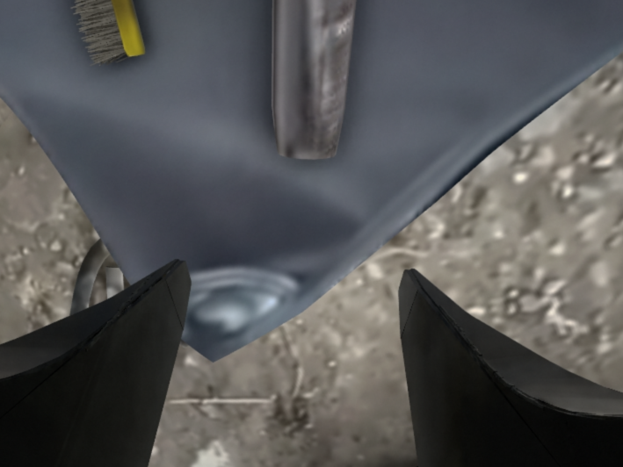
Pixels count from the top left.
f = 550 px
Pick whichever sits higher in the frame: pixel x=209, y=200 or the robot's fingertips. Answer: pixel x=209, y=200
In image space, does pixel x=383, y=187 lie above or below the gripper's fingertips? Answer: above
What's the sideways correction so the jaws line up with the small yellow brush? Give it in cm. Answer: left: 7.9
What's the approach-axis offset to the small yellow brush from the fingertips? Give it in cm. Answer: 10.6
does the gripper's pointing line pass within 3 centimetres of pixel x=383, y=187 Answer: no
